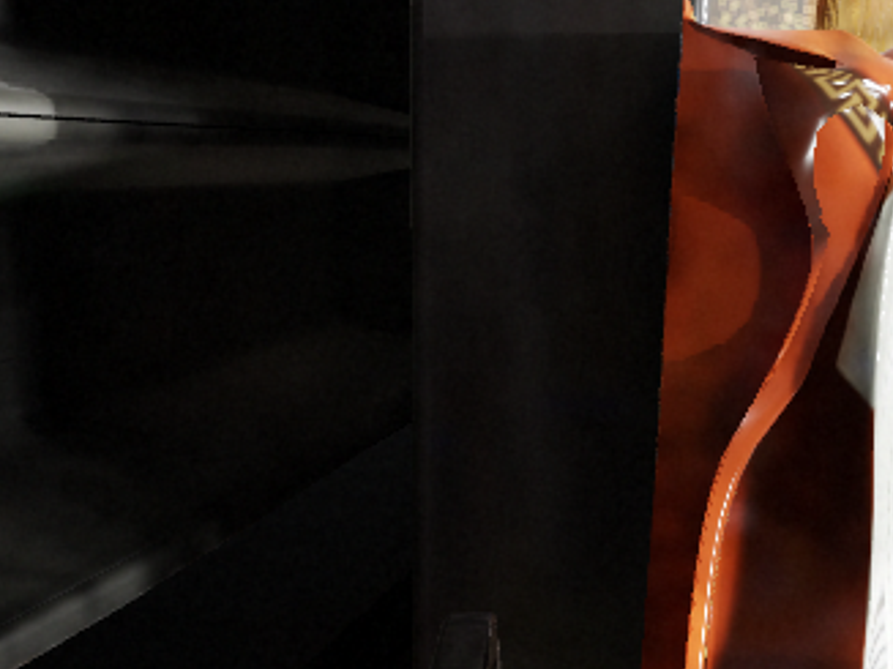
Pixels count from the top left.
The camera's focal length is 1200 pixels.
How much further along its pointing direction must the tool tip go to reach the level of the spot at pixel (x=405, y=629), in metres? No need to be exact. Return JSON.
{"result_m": 0.10}
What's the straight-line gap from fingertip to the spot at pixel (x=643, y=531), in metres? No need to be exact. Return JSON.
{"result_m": 0.03}
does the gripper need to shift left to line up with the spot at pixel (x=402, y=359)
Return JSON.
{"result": true}
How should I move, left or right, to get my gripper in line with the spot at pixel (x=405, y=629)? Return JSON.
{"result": "left"}
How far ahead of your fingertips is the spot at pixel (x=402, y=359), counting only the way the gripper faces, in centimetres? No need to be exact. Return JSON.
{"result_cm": 16}
